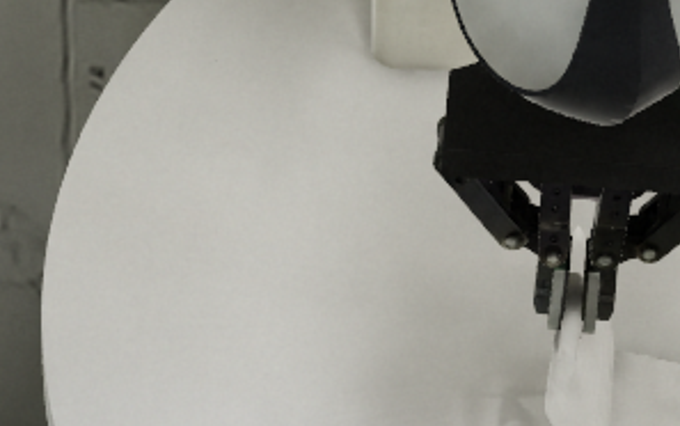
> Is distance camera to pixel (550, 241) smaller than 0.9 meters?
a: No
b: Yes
a
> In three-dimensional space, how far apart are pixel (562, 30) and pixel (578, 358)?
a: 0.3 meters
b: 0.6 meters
a
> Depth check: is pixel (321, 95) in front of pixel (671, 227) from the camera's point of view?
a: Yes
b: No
b
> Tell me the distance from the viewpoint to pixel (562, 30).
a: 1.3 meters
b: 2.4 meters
a
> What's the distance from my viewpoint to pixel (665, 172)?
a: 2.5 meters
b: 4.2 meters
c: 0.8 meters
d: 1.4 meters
d
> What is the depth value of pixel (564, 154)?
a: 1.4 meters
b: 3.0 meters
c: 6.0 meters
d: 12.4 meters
a
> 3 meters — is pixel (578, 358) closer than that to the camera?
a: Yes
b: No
a
